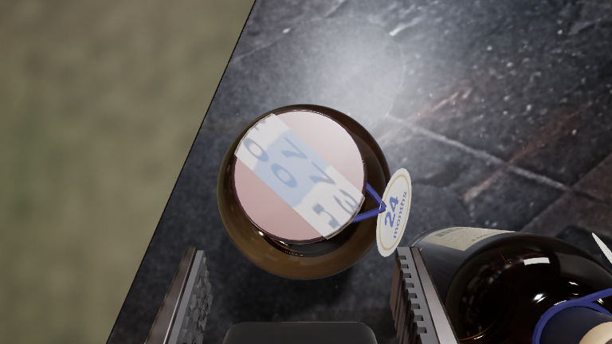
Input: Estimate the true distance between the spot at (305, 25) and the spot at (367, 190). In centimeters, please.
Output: The distance is about 23.3 cm.
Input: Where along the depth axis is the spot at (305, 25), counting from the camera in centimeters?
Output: It's 39.6 cm away.
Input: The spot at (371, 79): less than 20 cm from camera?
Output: no
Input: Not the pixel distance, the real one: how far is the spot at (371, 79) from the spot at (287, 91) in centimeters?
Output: roughly 7.2 cm
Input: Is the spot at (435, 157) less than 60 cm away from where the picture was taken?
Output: yes
